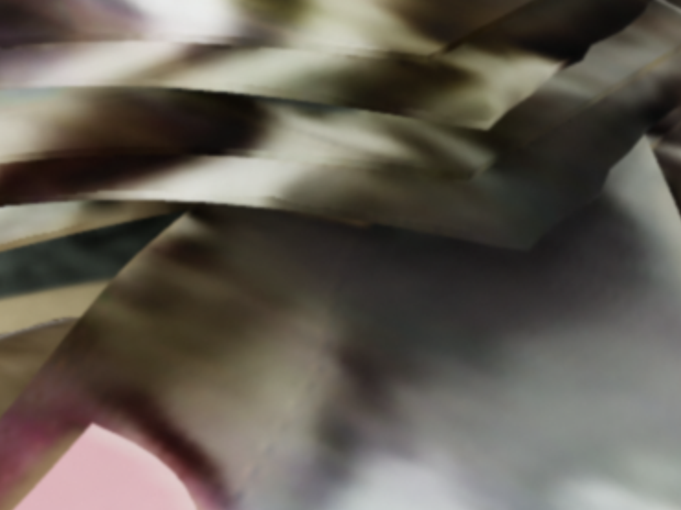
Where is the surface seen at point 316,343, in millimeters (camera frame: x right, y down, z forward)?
(-4, 14, 329)

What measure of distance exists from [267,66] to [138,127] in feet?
0.083

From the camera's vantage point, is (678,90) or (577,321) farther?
(678,90)

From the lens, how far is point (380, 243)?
1.161 feet

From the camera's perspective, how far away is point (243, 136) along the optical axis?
1.147ft

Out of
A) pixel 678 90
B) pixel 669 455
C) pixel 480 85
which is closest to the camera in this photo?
pixel 669 455

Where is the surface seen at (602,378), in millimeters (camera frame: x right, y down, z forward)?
(42, 20, 329)

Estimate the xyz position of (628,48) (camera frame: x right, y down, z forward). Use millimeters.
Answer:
(54, -38, 380)

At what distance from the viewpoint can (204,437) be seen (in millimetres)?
313

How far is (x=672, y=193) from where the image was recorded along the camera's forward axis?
36.8 cm

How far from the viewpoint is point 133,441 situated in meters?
0.312

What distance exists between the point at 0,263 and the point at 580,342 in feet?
0.380

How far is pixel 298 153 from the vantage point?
13.61 inches

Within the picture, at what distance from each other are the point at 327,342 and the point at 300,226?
32mm

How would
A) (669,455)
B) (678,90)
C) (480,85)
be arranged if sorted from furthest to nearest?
(678,90) > (480,85) > (669,455)

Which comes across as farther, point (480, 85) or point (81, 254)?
point (81, 254)

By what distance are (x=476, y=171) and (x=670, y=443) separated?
58 mm

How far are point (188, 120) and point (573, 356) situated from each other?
7.9 cm

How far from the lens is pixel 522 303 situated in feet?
1.121

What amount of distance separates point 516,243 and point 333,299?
32 mm

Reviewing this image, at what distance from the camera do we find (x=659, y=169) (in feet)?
1.205

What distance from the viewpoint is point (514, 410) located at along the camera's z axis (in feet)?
1.062

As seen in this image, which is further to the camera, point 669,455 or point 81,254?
point 81,254
